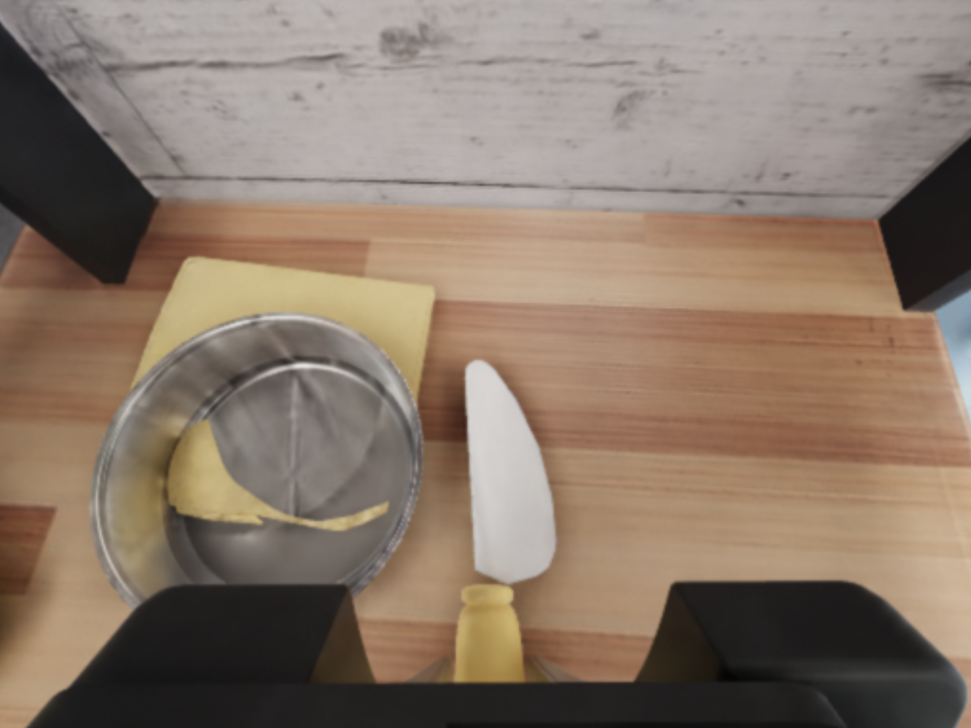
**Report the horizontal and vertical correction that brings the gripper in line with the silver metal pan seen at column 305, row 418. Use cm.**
6.6 left, then 5.3 up

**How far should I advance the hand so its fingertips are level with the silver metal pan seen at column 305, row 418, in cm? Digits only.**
5.9

